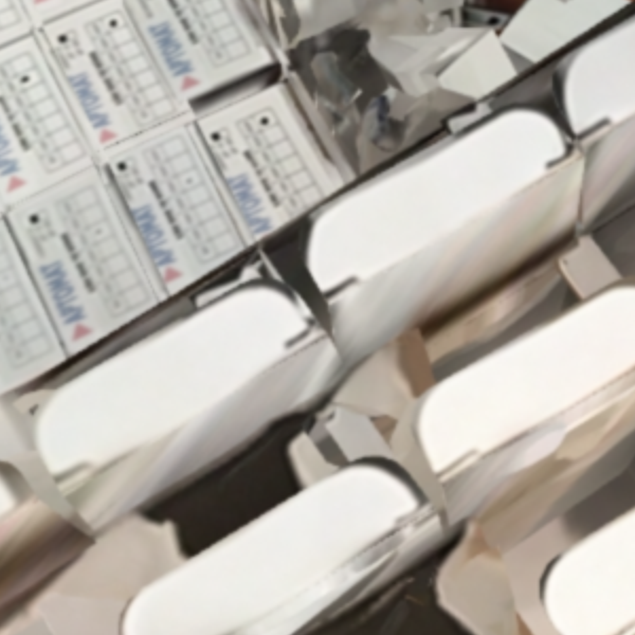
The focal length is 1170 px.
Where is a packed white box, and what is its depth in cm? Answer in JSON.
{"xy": [128, 79], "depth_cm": 38.3}
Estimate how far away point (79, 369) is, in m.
0.24
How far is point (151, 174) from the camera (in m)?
0.37
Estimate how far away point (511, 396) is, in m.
0.20
